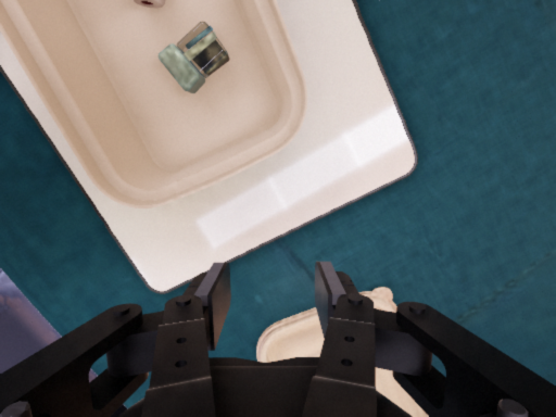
the depth at pixel <354, 343>? Reply in plain English.
The range from the camera to pixel <354, 343> is 7.7 cm.
Which of the small pencil sharpener at <180, 61> or pixel <340, 111> is the shorter distance from the camera? Reply in plain English.
Between the small pencil sharpener at <180, 61> and pixel <340, 111>, the one that comes first in depth is the small pencil sharpener at <180, 61>.
Give an estimate of the distance between pixel <9, 316> and the small pencil sharpener at <180, 61>. Reply in plain English.
The estimated distance from the small pencil sharpener at <180, 61> to pixel <9, 316> is 41.1 cm.
Is pixel <9, 316> at a shallower depth than pixel <174, 121>?
no
Is pixel <239, 77> less than 8 cm away from where the picture was taken?
no
